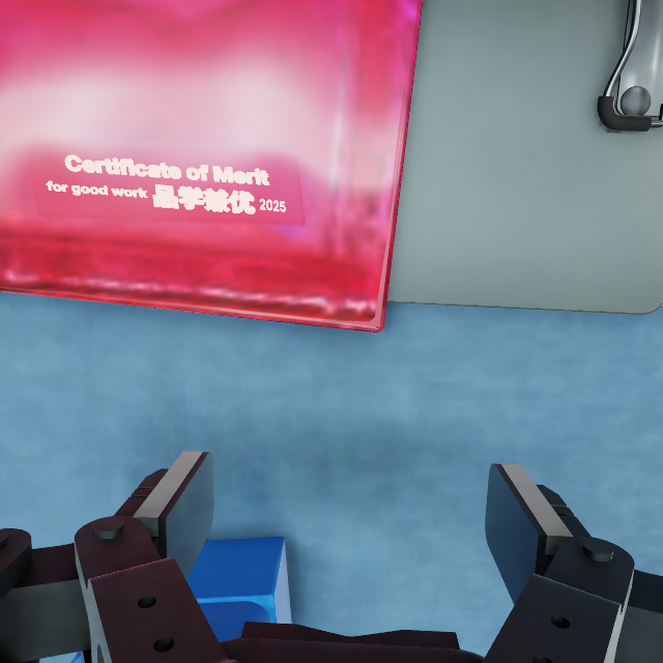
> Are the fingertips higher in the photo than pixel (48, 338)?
No.
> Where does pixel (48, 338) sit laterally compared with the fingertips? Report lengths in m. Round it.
The horizontal offset in the image from the tool tip to pixel (48, 338) is 0.11 metres to the left.
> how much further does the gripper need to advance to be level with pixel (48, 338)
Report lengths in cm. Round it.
In the gripper's forward direction, the gap from the tips to pixel (48, 338) measures 6 centimetres.
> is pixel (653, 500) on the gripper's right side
Yes
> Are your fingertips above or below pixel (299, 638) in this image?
The fingertips appear above pixel (299, 638) in the image.
